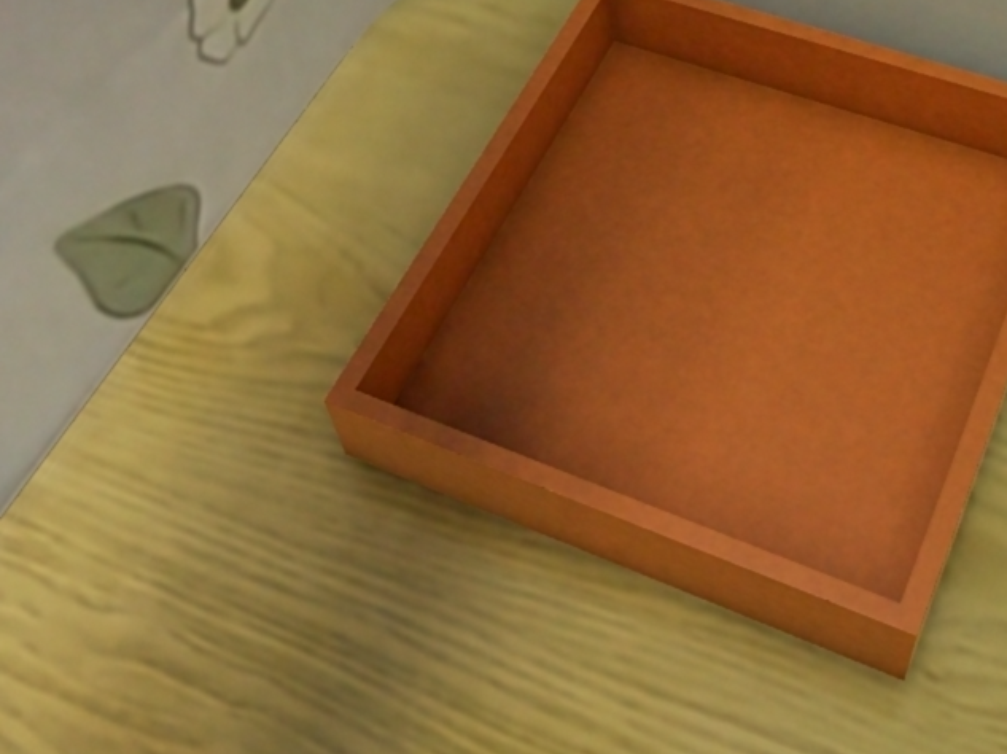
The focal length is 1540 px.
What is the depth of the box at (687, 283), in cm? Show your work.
True size ≈ 21.3 cm
Endpoints: (452, 200), (1005, 396)
Size in pixels = √((1005 - 452)² + (396 - 200)²) = 587 px
Depth = focal length × true size / size in pixels = 1540 × 21.3 / 587 = 55.9 cm
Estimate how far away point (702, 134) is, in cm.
63.9
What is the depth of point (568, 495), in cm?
50.6
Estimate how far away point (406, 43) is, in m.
0.685
